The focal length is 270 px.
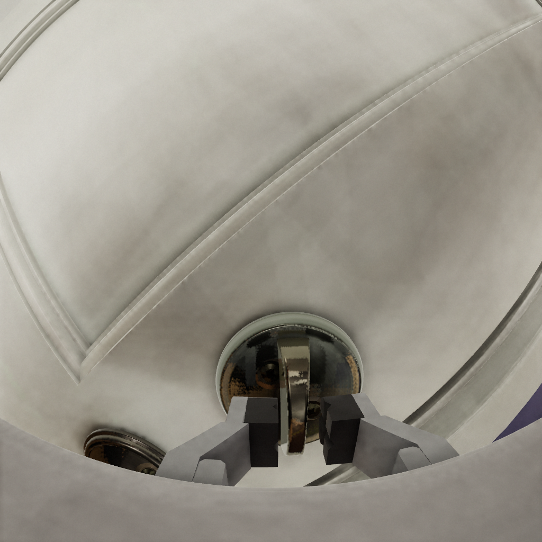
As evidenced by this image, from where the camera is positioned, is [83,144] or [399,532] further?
[83,144]

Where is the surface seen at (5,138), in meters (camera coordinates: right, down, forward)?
(-0.203, -0.101, 0.116)

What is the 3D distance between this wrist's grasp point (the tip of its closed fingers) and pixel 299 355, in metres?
0.020

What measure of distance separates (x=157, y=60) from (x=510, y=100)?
0.219 metres

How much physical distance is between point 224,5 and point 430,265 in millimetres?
195

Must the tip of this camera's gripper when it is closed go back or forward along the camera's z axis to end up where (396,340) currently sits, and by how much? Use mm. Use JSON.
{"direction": "forward", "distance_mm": 24}

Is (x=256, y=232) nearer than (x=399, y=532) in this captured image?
No

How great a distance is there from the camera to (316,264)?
10.6cm

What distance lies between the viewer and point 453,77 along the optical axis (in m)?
0.098

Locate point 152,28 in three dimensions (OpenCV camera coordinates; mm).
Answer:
(-77, -156, 112)

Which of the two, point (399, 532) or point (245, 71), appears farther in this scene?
point (245, 71)

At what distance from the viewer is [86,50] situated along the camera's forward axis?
0.112 metres

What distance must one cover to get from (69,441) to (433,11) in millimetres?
395

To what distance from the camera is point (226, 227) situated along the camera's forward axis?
0.109 meters

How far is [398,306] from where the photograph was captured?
10.7cm

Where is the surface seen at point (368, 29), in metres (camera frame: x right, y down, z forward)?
(0.060, -0.149, 0.112)

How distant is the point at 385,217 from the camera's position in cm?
10.4

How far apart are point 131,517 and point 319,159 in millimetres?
122

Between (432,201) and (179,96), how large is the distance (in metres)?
0.135

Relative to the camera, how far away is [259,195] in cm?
10.8

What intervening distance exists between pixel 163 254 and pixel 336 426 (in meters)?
0.104

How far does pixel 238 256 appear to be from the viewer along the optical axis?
0.105 meters

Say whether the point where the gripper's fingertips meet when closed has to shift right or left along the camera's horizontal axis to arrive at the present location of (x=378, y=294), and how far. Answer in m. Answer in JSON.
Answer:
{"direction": "right", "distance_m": 0.035}

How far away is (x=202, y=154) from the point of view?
0.391ft

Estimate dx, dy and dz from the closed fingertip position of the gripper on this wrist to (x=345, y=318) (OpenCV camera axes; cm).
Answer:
(2.1, -2.9, 2.3)
